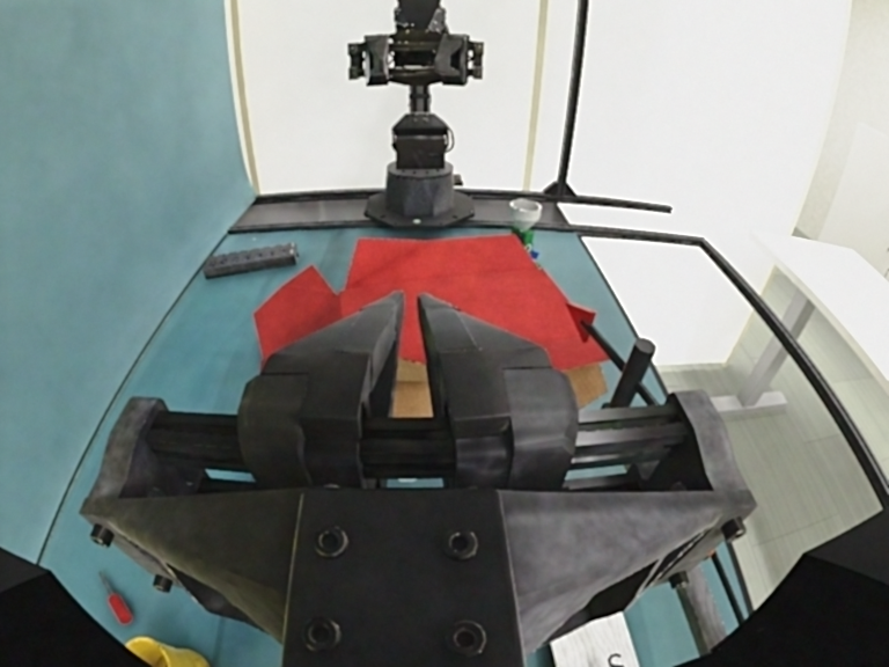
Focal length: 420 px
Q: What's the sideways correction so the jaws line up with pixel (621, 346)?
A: It's 25.6 cm right.
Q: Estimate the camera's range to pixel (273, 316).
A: It's about 47.6 cm away.
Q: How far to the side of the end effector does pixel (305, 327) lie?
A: For pixel (305, 327): 13.4 cm left.
